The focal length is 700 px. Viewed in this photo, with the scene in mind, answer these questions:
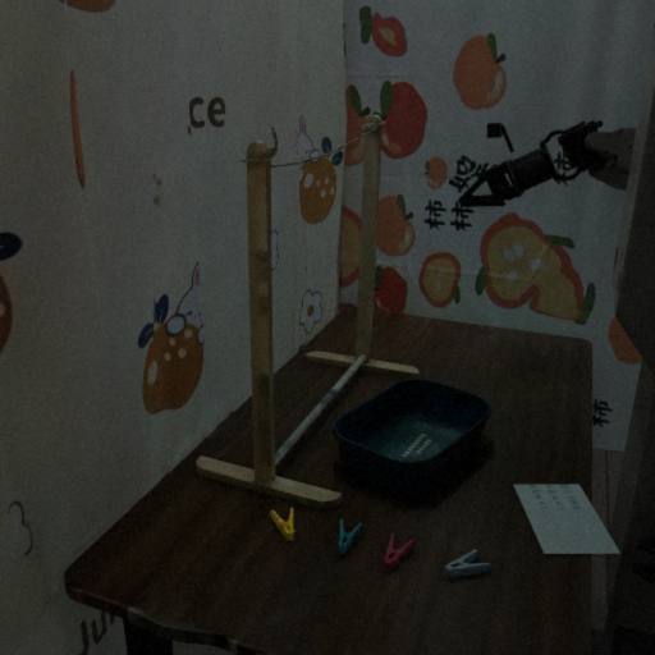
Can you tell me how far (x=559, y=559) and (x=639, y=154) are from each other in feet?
1.619

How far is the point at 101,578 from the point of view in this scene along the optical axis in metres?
0.811

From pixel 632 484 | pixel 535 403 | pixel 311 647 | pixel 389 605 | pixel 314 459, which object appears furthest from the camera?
pixel 535 403

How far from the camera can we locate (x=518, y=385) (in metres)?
1.285

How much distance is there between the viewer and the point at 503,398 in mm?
1237

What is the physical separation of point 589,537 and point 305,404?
0.508 m

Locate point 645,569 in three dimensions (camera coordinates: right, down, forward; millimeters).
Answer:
(393, 300, 868)

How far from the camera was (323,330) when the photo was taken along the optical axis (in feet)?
5.003

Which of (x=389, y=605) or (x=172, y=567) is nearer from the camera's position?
(x=389, y=605)

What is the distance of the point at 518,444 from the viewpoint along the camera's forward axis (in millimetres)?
1094

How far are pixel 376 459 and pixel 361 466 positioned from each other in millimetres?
37

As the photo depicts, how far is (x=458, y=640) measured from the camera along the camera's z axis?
0.731m

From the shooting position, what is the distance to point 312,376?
1.312 meters

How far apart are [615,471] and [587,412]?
4.326 feet

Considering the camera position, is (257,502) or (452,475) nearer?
(257,502)

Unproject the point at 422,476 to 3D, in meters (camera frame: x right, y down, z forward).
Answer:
(0.128, 0.201, 0.946)

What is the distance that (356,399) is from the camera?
122.8 centimetres
